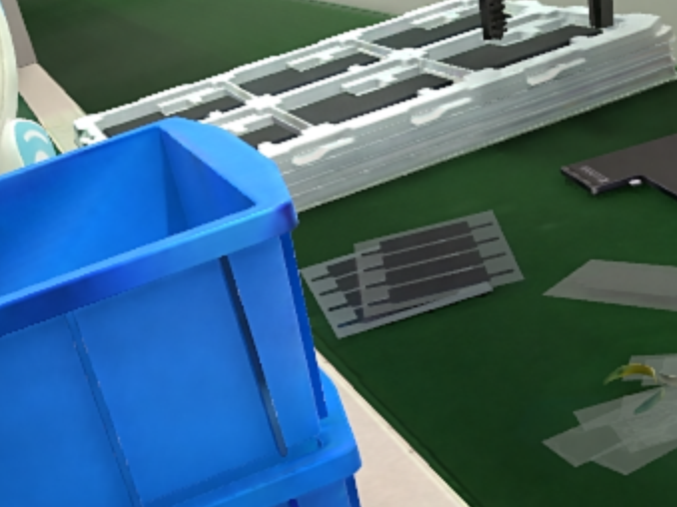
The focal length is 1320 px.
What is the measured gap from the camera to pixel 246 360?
29.4cm

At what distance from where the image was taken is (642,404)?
399 mm

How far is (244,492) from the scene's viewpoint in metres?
0.29

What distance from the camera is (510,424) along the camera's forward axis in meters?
0.43

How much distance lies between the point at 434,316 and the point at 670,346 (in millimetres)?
106

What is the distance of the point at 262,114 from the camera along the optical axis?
2.671ft

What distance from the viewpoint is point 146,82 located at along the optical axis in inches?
48.54

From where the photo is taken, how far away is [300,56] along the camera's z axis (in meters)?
0.96

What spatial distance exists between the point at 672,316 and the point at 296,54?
1.757 feet

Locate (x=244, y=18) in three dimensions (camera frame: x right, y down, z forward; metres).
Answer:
(-0.104, -0.261, 1.458)

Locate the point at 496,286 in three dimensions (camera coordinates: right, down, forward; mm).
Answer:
(64, 13, 538)

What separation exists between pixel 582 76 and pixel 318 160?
15.7cm

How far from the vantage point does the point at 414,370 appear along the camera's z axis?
483 mm

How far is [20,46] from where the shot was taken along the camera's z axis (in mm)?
1578

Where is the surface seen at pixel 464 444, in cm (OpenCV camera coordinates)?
(4.0, 6.1, 42.1)

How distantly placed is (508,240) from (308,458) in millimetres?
299
